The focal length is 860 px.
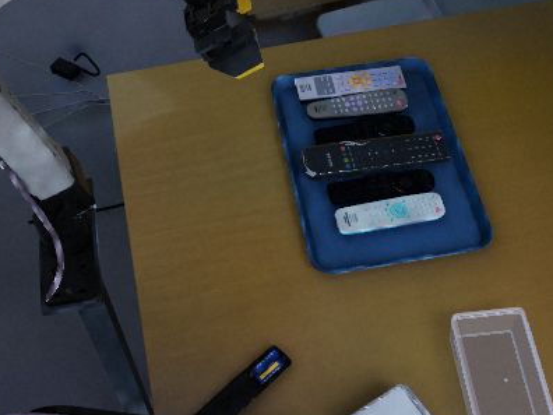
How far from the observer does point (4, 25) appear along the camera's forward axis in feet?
8.378

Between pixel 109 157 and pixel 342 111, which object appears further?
pixel 109 157

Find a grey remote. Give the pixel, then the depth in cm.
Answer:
(337, 109), 130.8 cm

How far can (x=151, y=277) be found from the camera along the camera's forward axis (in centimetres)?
117.5

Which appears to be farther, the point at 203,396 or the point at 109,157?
the point at 109,157

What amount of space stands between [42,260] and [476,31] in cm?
79.4

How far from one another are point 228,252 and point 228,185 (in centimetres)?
11.6

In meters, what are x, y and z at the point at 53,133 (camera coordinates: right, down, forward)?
(-0.596, -0.198, 2.312)

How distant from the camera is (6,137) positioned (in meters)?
0.974

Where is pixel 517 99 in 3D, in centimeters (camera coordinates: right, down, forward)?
(38.0, -17.0, 134.3)

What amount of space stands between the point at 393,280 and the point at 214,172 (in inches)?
12.33

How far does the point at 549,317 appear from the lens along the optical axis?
1124 millimetres

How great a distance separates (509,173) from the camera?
49.63 inches

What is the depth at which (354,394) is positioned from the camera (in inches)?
42.14

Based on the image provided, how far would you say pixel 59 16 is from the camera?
8.441ft

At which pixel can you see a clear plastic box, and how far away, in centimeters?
(520, 394), 100.4 centimeters

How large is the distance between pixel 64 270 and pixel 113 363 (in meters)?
0.372

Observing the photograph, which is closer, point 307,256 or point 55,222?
point 55,222

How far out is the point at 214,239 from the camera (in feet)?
3.961

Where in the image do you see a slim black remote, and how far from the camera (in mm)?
(341,196), 1221 mm

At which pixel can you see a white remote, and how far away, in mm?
(397,207), 1200 mm
